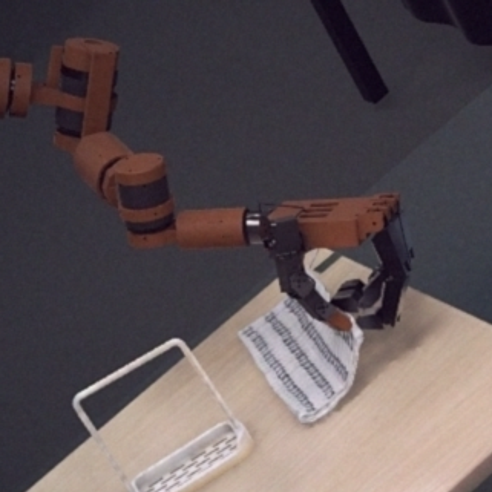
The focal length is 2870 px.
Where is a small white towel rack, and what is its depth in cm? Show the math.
Location: (230, 436)
Endpoints: (109, 460), (218, 392)
Size in the image = √((218 - 109)² + (460 - 392)²) = 128 px
Real size ≈ 16.0 cm
Distance from the camera = focal length · real size / size in the image = 2870 · 16.0 / 128 = 358.8 cm
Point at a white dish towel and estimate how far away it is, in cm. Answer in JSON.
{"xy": [314, 385], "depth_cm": 364.1}
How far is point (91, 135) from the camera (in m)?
3.813
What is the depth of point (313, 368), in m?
3.672
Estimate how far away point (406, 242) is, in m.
3.628
